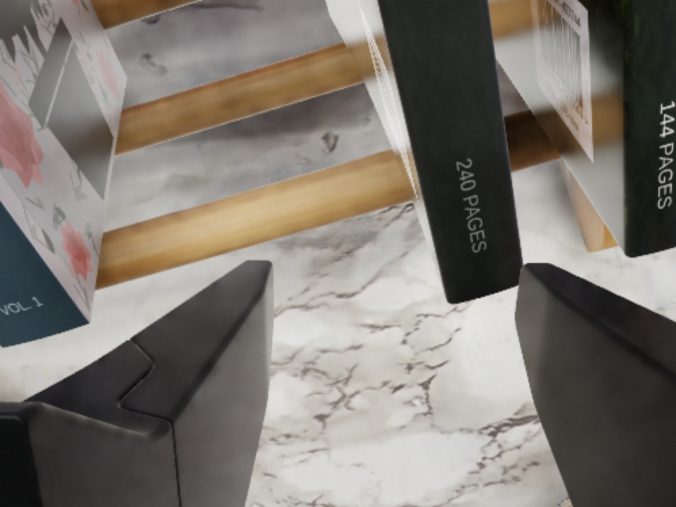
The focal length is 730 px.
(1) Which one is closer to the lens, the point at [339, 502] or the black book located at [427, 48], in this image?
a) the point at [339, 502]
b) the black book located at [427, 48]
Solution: b)
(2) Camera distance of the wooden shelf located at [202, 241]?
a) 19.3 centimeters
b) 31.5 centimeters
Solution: a)
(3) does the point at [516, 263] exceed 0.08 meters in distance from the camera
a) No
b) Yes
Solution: b)
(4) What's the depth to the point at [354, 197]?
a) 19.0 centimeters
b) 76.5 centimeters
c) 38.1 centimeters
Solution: a)
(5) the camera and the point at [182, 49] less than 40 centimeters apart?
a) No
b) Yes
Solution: b)
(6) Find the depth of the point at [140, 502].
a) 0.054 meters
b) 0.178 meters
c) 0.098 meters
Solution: a)
